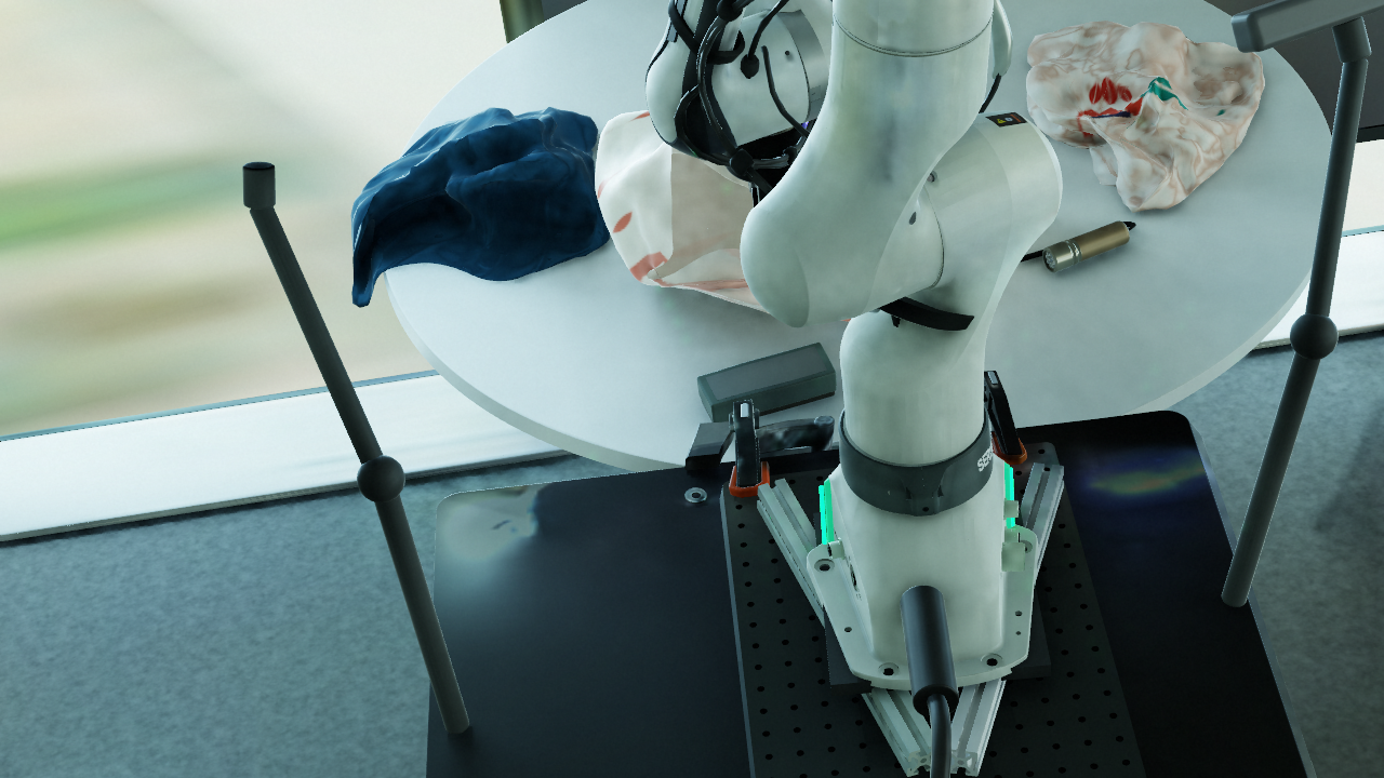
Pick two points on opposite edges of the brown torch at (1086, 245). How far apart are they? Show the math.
Real size ≈ 9.1 cm
Edge pixels: (1044, 262), (1128, 230)
Size in pixels = √((1128 - 1044)² + (262 - 230)²) = 90 px
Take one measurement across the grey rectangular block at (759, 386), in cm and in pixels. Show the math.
Real size ≈ 12.8 cm
Edge pixels: (702, 403), (833, 366)
Size in pixels = √((833 - 702)² + (403 - 366)²) = 136 px
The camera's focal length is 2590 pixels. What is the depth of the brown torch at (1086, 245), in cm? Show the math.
Depth = focal length × real size / size in pixels = 2590 × 9.1 / 90 = 261.9 cm
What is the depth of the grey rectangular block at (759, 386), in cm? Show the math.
Depth = focal length × real size / size in pixels = 2590 × 12.8 / 136 = 243.8 cm
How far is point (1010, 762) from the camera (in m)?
1.96
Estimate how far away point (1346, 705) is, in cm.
307.2
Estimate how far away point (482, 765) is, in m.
2.03
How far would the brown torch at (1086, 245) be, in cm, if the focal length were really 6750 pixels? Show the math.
Depth = focal length × real size / size in pixels = 6750 × 9.1 / 90 = 682.5 cm
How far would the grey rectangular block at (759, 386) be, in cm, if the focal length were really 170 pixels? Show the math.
Depth = focal length × real size / size in pixels = 170 × 12.8 / 136 = 16.0 cm
